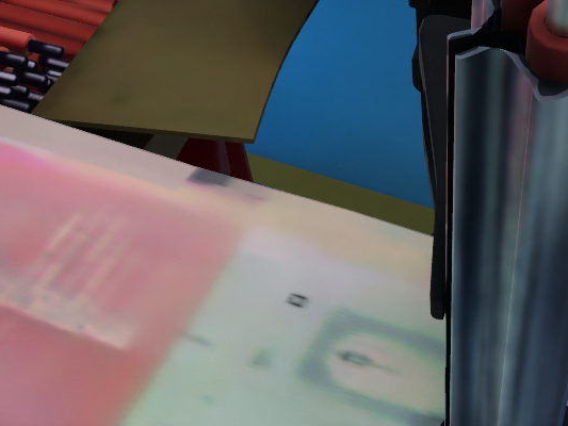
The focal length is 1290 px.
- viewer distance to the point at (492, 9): 254 mm.
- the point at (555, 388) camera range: 368 mm.
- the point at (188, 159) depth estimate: 1000 mm.
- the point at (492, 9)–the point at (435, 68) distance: 100 mm.
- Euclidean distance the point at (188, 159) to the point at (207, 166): 40 mm.
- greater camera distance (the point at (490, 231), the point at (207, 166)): The point at (207, 166).
